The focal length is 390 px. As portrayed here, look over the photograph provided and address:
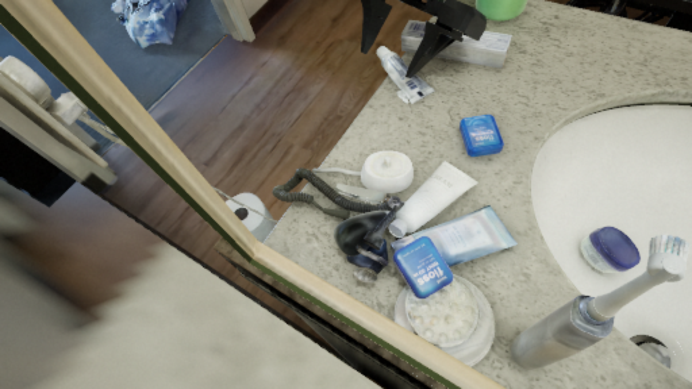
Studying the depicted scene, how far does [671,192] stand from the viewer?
0.526 metres

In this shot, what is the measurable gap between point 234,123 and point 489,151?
1.456 meters

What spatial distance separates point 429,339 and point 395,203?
0.146 meters

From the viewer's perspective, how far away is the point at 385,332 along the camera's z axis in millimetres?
243

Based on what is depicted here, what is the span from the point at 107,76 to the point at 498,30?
55.6 cm

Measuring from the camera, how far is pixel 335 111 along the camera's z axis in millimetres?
1674

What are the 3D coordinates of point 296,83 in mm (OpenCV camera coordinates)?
(-227, -514, 1795)

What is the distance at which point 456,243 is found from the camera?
0.394m

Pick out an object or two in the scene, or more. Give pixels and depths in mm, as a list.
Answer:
- white round charger [392, 165]: 448 mm
- crumpled white tube [396, 62]: 539 mm
- electric toothbrush [546, 345]: 267 mm
- light blue tube [466, 230]: 404 mm
- small capped container [612, 247]: 462 mm

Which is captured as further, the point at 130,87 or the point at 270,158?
the point at 130,87

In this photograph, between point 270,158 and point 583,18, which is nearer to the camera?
point 583,18

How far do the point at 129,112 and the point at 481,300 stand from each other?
0.337m

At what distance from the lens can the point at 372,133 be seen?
50.5 centimetres

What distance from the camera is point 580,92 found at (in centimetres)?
49.0

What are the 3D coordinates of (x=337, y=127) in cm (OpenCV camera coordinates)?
(-3.7, -28.0, 162.8)

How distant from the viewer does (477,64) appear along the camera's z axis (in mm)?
537

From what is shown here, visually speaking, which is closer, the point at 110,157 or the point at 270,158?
the point at 270,158

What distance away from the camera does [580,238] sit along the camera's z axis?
52.5 cm
